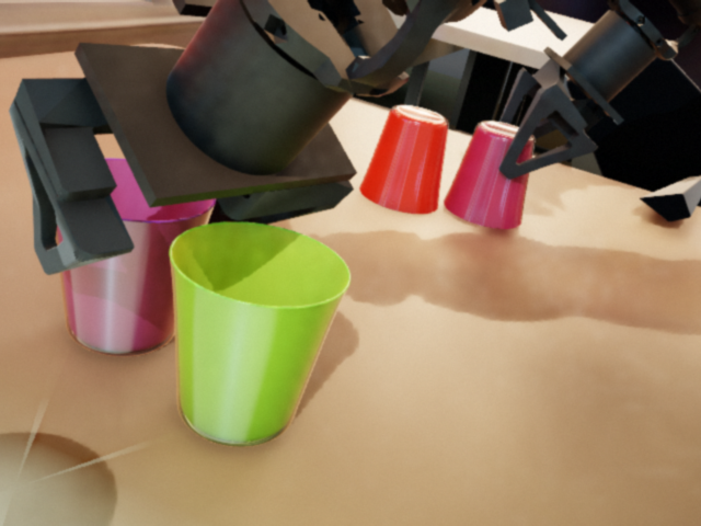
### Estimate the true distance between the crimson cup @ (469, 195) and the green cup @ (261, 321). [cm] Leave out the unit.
39.2

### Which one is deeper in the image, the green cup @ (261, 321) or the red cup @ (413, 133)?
red cup

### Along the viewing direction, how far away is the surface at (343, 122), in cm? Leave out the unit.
86.4

